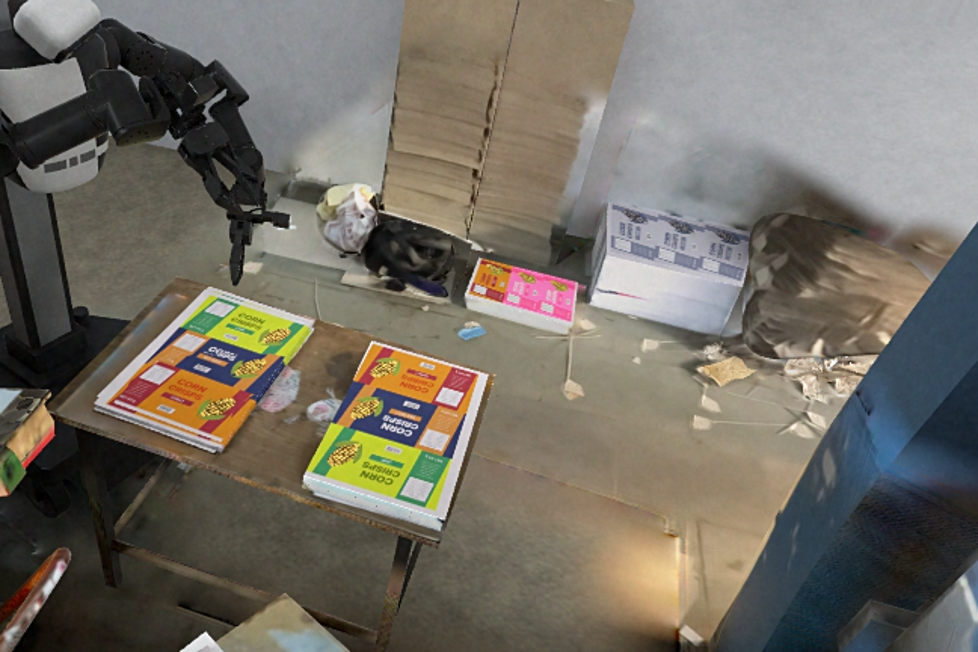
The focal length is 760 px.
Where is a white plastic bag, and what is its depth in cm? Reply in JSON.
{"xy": [359, 209], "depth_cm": 361.3}
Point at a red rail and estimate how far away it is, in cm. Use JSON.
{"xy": [24, 616], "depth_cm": 127.1}
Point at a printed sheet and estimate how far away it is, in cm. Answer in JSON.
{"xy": [206, 381], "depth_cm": 180.9}
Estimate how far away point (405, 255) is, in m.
3.364
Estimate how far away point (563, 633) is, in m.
2.256
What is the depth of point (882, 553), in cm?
159.2
